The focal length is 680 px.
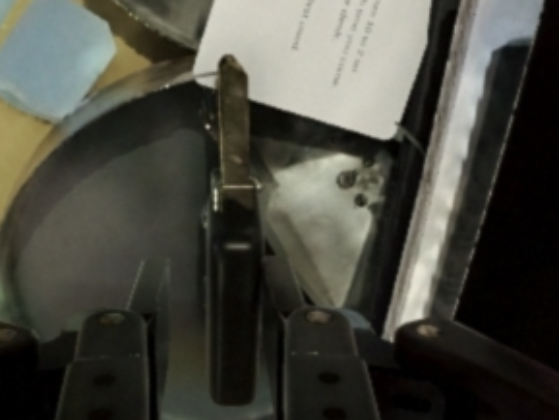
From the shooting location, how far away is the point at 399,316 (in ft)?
0.582

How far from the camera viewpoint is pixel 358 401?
0.092 metres

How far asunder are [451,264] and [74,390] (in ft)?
0.352

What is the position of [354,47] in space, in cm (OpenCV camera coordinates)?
(1.8, -3.9, 16.3)

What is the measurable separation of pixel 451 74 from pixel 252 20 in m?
0.047

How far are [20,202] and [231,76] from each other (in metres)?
0.072

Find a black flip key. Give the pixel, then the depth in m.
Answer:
(240, 283), 0.167 m

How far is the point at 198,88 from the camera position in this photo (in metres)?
0.174

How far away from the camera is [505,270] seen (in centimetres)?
15.6

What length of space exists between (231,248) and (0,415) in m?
0.066

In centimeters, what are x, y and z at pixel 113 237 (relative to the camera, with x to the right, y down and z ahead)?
(-4.8, 0.8, 19.2)

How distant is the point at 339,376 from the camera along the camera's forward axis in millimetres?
98

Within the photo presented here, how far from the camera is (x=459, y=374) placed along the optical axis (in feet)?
0.374

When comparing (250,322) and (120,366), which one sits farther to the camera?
(250,322)

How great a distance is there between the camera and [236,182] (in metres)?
0.168

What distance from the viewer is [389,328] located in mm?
180
